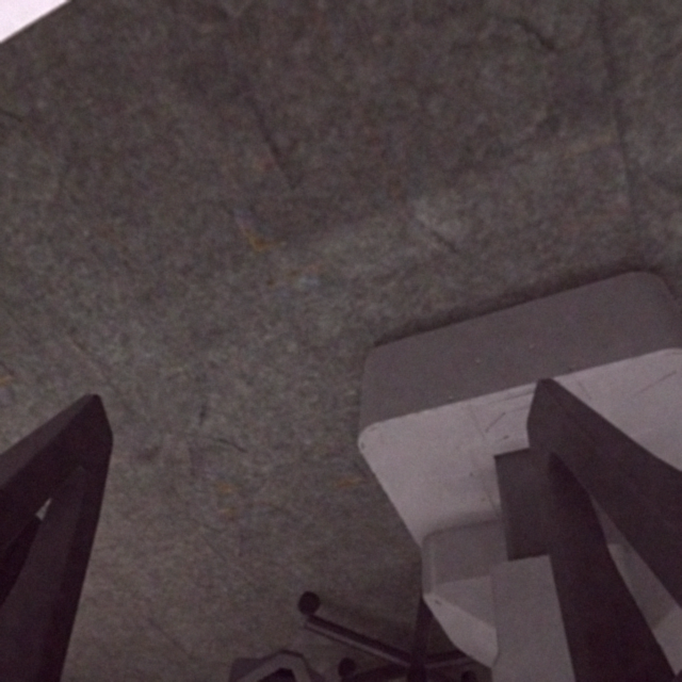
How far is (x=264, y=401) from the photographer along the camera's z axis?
4.197 ft

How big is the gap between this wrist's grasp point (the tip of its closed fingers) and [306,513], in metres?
1.418

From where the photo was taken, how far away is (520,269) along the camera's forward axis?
104.0cm

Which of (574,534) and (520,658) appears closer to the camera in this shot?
(574,534)

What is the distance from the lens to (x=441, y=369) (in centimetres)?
98.1

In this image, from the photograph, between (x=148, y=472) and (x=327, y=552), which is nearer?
(x=148, y=472)

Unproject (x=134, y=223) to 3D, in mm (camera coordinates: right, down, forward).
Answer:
(-340, -194, 1051)

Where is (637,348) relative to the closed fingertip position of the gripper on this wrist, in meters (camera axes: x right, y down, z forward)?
(0.398, -0.004, 0.709)

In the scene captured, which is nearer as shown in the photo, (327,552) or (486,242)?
(486,242)

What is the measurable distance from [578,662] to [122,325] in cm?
117.2

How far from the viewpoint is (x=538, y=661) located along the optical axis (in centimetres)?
70.6

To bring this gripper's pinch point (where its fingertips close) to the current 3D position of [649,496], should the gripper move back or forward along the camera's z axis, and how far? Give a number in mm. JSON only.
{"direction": "back", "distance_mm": 47}

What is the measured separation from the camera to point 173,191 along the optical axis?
100.9 centimetres

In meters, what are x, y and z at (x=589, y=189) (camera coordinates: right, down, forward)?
(0.370, -0.226, 0.946)

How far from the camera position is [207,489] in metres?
1.473

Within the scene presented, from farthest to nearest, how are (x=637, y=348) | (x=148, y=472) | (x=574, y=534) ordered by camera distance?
(x=148, y=472) > (x=637, y=348) > (x=574, y=534)

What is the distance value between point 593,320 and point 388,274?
0.331 metres

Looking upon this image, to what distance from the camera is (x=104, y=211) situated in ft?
3.420

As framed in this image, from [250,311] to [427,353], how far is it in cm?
33.2

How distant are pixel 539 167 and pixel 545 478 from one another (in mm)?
892

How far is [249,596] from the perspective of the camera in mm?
1748

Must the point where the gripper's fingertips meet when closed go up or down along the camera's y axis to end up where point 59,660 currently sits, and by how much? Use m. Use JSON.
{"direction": "down", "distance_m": 0.043}

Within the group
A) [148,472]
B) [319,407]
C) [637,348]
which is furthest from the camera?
[148,472]

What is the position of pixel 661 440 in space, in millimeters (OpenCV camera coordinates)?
(463, 144, 920)

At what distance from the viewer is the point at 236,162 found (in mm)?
970

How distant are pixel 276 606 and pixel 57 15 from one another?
4.934ft

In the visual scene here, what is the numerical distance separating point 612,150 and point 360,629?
145.0 cm
